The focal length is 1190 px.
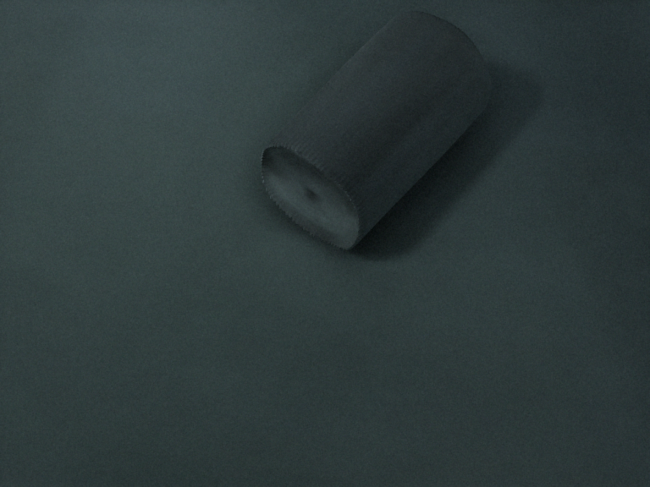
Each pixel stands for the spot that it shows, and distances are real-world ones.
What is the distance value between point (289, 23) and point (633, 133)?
118mm

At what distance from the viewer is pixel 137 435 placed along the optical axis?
1.000 feet

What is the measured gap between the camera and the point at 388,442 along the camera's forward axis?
298mm

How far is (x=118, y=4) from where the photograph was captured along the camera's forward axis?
407 mm

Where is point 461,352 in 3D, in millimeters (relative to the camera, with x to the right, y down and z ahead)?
(36, 28, 312)

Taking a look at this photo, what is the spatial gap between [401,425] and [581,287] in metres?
0.064

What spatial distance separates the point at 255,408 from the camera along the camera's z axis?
0.307 m

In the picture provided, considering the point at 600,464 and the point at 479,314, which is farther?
the point at 479,314

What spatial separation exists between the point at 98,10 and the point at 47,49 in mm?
23

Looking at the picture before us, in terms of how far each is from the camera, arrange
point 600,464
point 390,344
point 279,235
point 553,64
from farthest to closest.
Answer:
point 553,64
point 279,235
point 390,344
point 600,464

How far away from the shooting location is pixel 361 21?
392mm

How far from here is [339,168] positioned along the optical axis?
0.308 metres

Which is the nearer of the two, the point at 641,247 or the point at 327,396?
the point at 327,396

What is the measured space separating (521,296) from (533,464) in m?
0.050

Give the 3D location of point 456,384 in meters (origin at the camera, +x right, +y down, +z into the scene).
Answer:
(0.034, 0.036, 0.306)

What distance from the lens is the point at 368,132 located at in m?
0.314

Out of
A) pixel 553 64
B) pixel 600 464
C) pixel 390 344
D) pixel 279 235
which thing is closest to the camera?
pixel 600 464

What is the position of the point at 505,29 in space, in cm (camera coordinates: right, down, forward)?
(5.8, -6.9, 38.4)

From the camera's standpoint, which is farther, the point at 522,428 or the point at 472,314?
the point at 472,314

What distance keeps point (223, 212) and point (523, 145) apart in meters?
0.091

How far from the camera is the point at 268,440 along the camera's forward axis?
30.1 cm

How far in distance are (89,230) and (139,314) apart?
0.035 meters

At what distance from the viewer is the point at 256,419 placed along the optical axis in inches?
12.00
